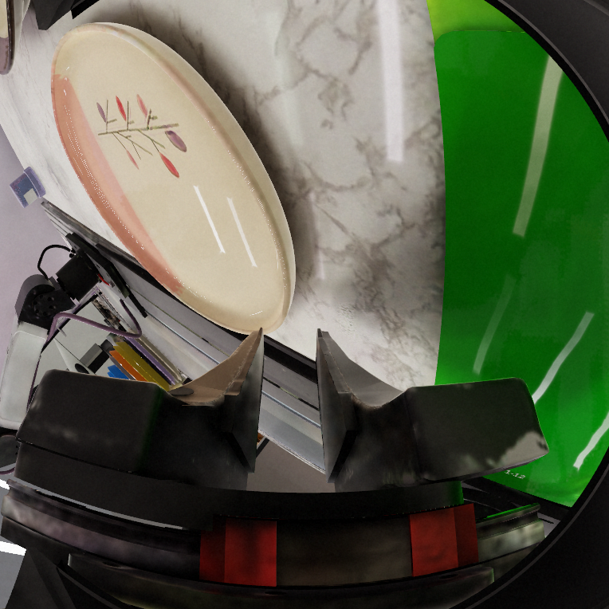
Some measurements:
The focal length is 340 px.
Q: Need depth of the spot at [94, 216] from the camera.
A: About 12.8 inches from the camera.
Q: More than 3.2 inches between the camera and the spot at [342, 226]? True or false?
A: true
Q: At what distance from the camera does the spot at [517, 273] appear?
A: Estimated at 3.2 inches.
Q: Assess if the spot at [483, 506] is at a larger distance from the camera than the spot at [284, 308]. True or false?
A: true
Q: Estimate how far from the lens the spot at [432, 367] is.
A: Looks like 6.0 inches.
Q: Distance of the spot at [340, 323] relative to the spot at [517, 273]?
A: About 4.0 inches.
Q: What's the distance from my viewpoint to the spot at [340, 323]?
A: 6.7 inches or so.
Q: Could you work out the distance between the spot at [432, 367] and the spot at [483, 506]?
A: 5.7 inches
